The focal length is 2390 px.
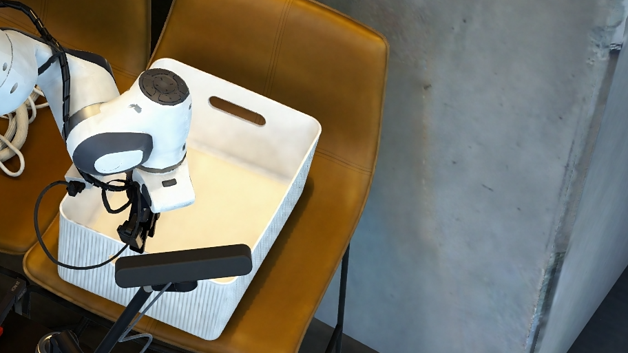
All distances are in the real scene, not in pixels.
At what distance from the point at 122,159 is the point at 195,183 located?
0.606 metres

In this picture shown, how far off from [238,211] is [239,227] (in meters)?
0.033

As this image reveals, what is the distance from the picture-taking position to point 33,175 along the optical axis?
12.542 feet

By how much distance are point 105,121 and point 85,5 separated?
0.758m

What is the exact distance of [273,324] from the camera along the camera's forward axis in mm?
3663

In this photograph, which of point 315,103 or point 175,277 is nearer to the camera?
point 175,277

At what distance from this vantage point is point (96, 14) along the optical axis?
3939 mm

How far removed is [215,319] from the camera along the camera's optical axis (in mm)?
3591

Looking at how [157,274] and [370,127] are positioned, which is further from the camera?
[370,127]

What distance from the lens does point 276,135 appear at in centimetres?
381.2

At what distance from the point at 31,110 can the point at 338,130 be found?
1.689ft

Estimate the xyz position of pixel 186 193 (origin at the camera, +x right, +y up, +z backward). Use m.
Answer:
(-0.177, -0.024, -3.318)

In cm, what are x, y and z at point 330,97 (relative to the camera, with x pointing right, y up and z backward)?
(2.6, 12.7, -382.1)

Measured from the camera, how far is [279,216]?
12.128 feet

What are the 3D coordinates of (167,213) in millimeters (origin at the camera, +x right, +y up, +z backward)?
(-232, -59, -3789)

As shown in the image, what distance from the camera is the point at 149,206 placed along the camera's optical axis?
332.0 cm

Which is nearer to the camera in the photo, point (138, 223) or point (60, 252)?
point (138, 223)

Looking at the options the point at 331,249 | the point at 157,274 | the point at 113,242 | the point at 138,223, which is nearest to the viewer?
the point at 157,274

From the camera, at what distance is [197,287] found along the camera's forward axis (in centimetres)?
354.1

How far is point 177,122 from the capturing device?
10.640ft

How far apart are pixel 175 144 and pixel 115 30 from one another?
2.275 feet

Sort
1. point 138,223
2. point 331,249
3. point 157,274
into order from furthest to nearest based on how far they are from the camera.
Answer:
point 331,249 → point 138,223 → point 157,274

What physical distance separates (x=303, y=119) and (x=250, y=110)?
0.297ft
